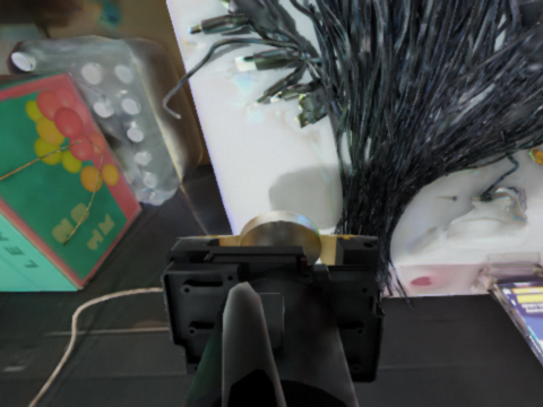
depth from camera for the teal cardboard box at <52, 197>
427 mm.
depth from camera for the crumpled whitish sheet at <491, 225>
235 mm.
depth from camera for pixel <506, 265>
311 mm.
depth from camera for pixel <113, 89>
476 mm.
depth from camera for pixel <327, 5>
138 mm.
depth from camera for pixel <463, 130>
188 mm.
